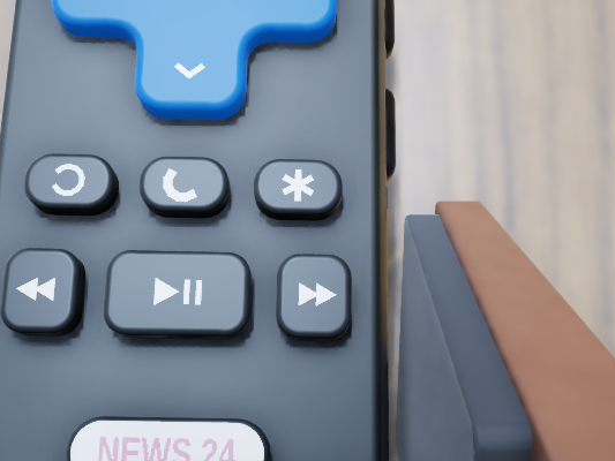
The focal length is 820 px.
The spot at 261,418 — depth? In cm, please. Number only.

7.6

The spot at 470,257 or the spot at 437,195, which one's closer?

spot at 470,257

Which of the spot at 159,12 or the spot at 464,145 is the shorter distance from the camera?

spot at 159,12

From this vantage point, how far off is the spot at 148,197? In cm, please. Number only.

7.8

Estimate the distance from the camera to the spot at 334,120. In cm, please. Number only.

8.3

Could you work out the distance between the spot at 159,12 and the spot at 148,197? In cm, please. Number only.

1.9

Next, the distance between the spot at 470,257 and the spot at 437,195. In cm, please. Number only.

5.3

